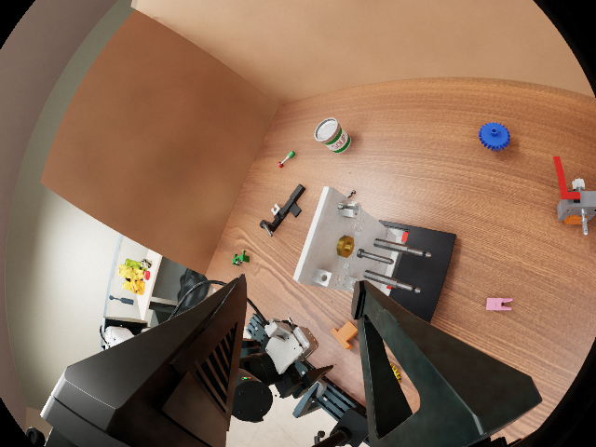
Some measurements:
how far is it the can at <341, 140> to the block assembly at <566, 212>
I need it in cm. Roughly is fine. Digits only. 52
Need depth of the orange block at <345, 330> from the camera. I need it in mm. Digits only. 426
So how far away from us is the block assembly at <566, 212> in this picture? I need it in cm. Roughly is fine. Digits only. 19
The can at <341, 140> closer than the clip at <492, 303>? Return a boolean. False
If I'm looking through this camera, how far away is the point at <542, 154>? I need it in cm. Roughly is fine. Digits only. 26
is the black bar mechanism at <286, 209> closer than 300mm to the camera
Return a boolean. False
